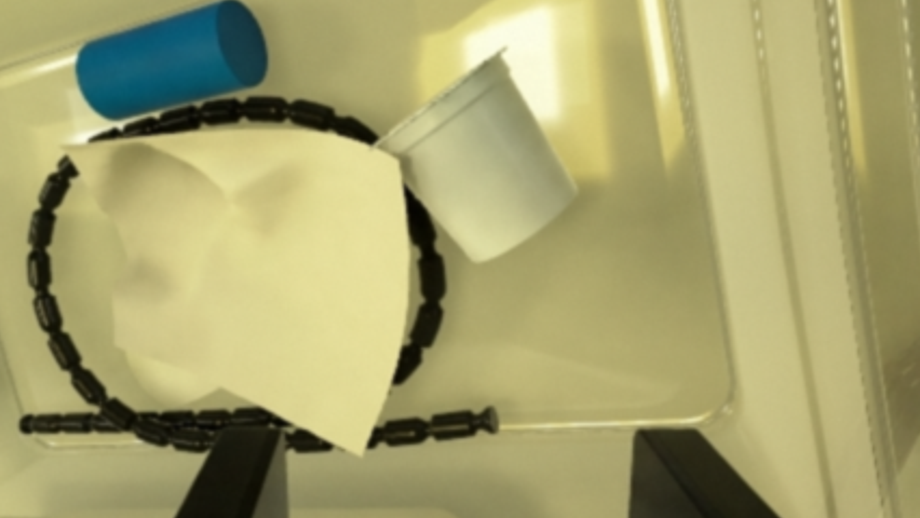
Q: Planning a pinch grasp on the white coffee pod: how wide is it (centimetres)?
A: around 4 centimeters
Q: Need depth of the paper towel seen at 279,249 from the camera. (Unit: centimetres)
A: around 25 centimeters
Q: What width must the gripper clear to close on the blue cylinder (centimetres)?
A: around 3 centimeters
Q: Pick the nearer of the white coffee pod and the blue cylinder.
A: the white coffee pod
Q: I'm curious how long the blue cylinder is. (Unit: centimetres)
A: around 6 centimeters
